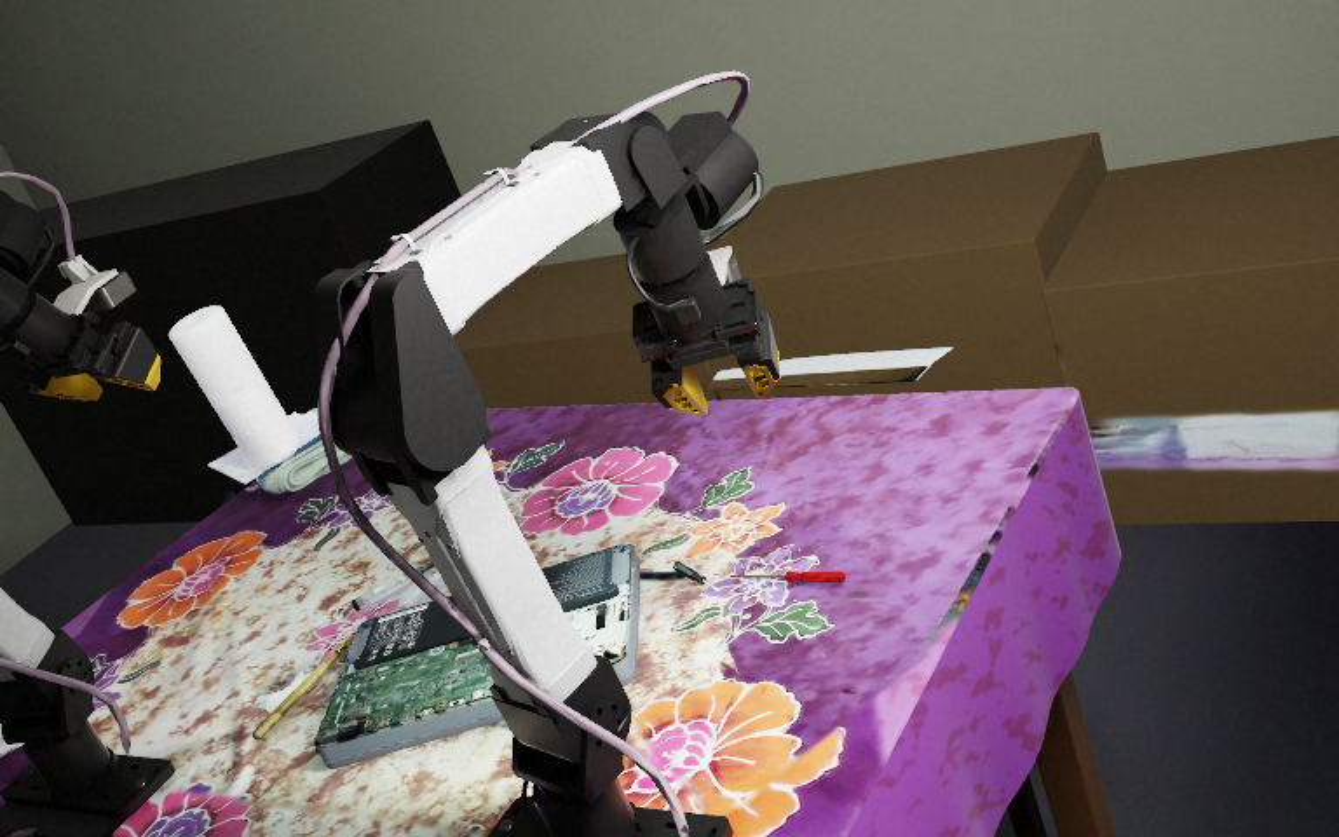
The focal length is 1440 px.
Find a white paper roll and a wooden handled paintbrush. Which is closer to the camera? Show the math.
White paper roll: at (262, 443), depth ≈ 191.5 cm
Wooden handled paintbrush: at (286, 705), depth ≈ 141.1 cm
Comparison: 141.1 < 191.5
Closer to the camera: wooden handled paintbrush
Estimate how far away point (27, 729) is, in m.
1.377
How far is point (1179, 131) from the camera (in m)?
2.693
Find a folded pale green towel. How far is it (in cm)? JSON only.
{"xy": [283, 478], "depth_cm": 192.3}
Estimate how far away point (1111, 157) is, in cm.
277.7
